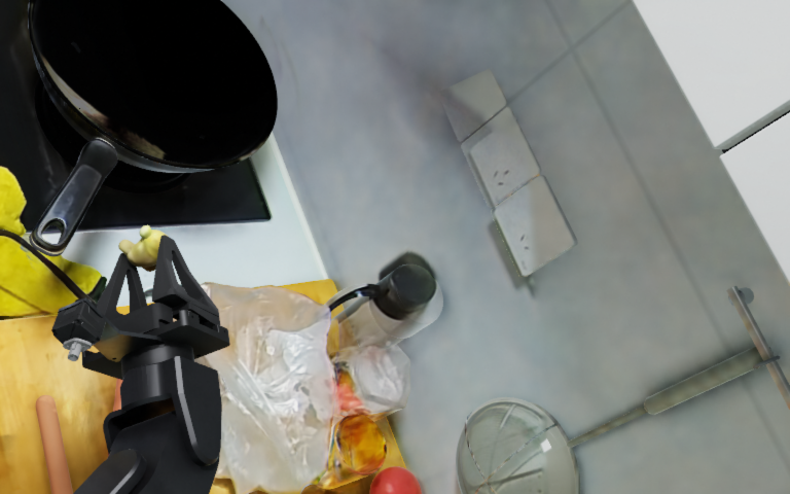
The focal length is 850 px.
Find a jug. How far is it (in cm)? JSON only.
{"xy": [355, 318], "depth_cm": 106.9}
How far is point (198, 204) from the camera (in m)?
1.141
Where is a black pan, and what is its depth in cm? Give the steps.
Location: (116, 86)
Edges: (74, 127), (273, 126)
Size in pixels = √((273 − 74)² + (127 − 126)²) = 199 px
Physical size ≈ 24.7 cm
Depth = focal length × physical size ÷ size in pixels = 850 × 24.7 ÷ 199 = 105.5 cm
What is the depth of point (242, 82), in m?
1.150
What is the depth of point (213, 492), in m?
0.942
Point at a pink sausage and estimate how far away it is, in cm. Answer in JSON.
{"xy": [50, 431], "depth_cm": 84.8}
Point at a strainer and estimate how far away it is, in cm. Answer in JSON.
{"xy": [510, 434], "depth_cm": 95.8}
